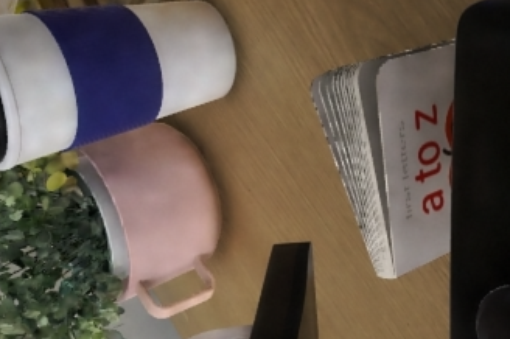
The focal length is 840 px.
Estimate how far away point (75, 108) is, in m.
0.486
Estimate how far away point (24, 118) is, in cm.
46.5
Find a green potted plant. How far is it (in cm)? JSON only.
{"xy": [76, 188], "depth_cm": 55.2}
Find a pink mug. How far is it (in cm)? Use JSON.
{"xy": [156, 207], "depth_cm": 58.4}
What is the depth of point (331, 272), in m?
0.559
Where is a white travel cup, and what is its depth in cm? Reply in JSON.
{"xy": [42, 89], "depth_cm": 46.8}
